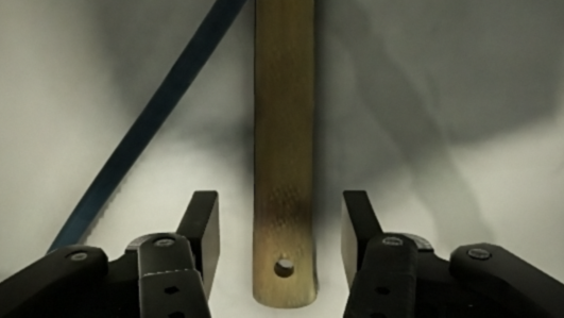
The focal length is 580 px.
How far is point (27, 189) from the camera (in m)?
0.24
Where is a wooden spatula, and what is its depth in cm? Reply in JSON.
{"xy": [294, 48], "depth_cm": 21.5}
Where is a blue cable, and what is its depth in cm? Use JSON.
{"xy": [139, 140], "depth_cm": 19.1}
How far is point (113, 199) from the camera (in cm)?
24.0
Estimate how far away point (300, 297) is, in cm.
24.0
